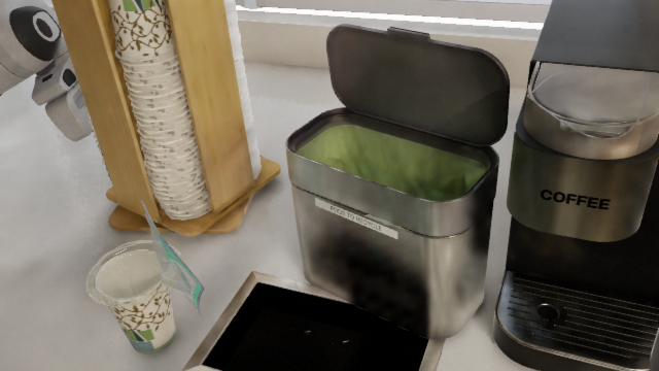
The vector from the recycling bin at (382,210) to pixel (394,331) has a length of 21.4 cm.
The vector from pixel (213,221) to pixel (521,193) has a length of 51.8 cm.
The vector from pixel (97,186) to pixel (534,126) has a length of 81.7 cm.
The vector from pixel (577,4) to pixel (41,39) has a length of 75.1 cm.
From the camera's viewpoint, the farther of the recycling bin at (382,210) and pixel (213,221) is pixel (213,221).
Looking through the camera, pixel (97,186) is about 108.9 cm away.
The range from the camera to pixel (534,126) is 55.0 cm.
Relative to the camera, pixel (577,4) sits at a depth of 73.7 cm.
